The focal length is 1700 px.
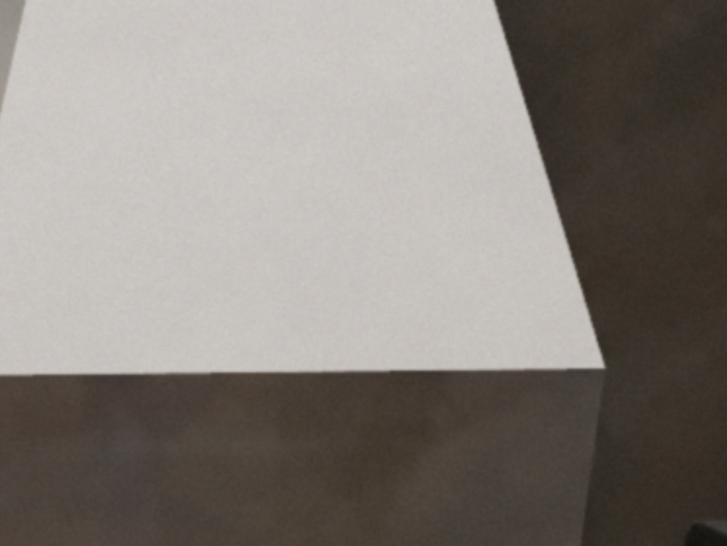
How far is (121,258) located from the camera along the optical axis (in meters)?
0.081

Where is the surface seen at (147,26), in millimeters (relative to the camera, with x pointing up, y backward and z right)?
(15, -101, -13)

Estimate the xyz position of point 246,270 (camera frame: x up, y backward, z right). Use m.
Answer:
(0.000, -0.081, -0.006)

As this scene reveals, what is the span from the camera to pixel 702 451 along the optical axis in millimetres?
182

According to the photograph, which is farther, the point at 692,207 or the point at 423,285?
the point at 692,207

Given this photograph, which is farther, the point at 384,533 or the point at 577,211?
the point at 577,211

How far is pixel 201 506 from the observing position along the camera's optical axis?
0.258 ft

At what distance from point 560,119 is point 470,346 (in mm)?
95

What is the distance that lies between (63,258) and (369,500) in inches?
0.73

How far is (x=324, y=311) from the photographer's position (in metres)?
0.078

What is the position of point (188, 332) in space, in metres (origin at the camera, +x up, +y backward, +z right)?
(-0.003, -0.076, -0.008)

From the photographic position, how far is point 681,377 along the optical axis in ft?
0.587

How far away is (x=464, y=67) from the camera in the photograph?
98mm

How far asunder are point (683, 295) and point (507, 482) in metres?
0.100

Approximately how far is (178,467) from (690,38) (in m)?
0.102

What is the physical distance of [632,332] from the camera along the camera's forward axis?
177 millimetres

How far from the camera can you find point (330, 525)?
0.262 ft

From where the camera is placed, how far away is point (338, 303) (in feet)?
0.258

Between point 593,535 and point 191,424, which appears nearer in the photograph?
point 191,424

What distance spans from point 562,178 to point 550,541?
0.093 metres
